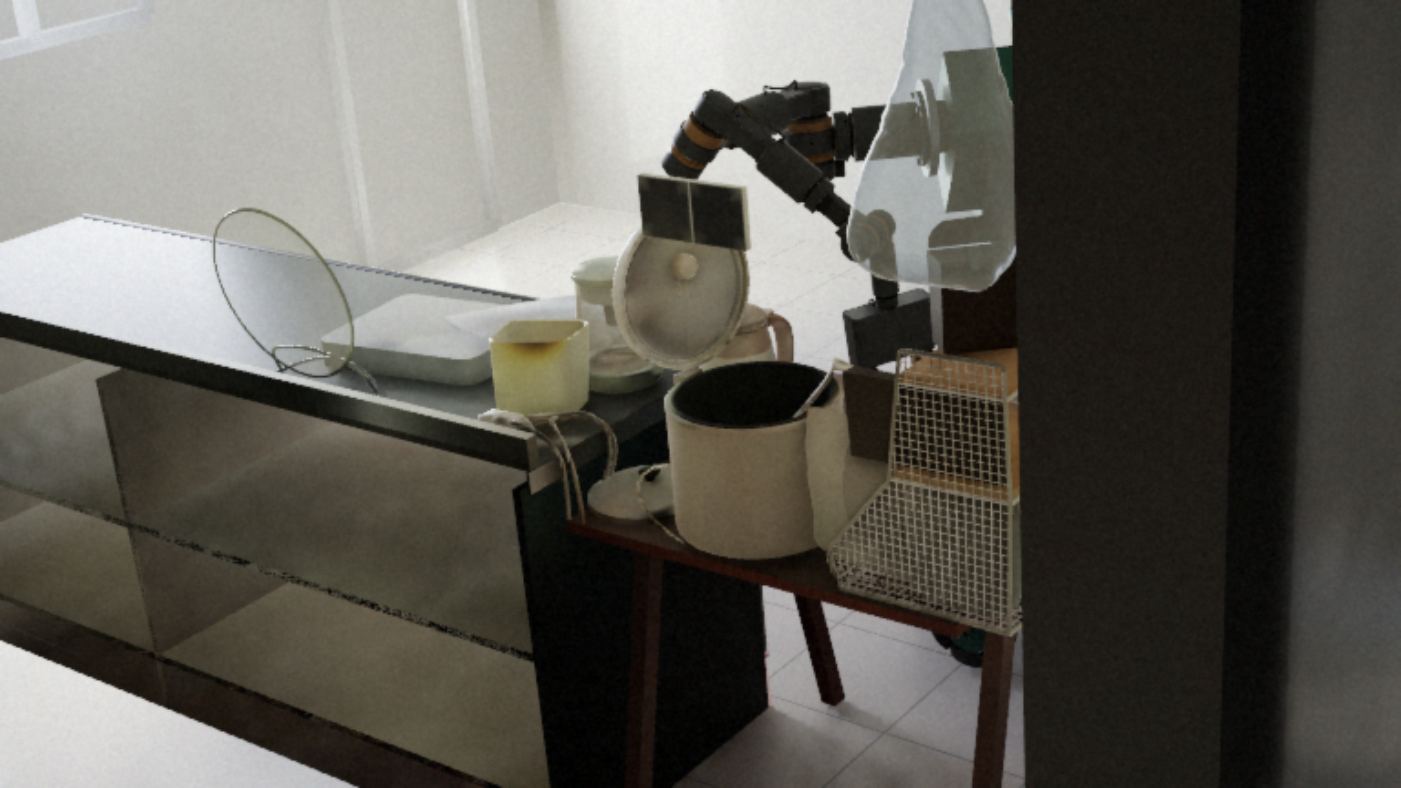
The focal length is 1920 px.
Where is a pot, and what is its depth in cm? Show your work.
Location: (785, 383)
Opposite edges: (747, 361), (747, 428)
Apparent size = 428 - 361 = 67 px
Actual size ≈ 10.7 cm
Distance = focal length * actual size / apparent size = 1920 * 10.7 / 67 = 306.6 cm
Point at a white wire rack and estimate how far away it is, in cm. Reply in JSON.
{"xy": [980, 380], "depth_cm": 243.5}
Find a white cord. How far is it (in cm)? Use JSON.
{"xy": [517, 418], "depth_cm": 301.3}
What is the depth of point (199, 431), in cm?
376.1
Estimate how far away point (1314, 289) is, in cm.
233.6
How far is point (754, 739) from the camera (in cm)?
356.1
